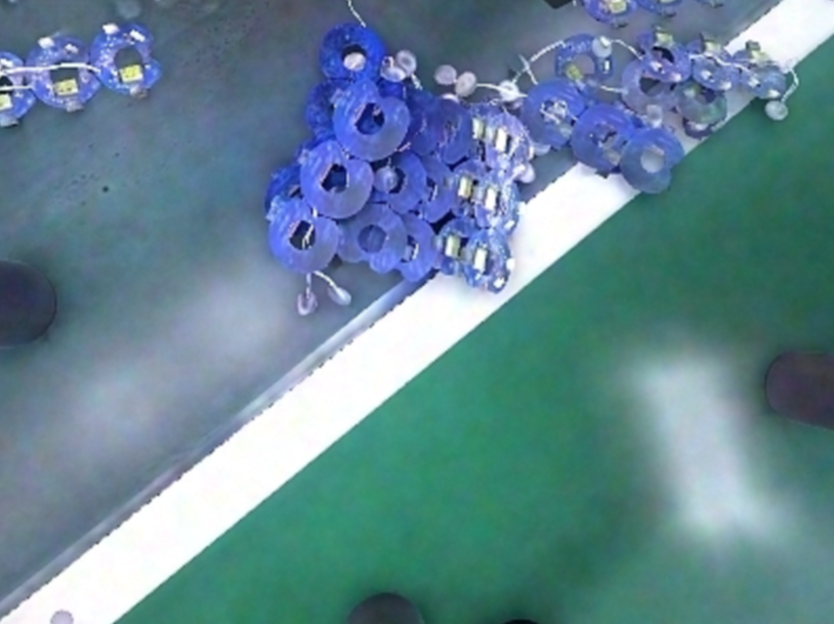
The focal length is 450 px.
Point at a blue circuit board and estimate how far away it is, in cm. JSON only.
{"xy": [127, 80], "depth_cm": 31.3}
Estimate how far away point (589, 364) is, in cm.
35.3
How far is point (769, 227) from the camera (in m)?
0.373
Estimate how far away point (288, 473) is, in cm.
32.3
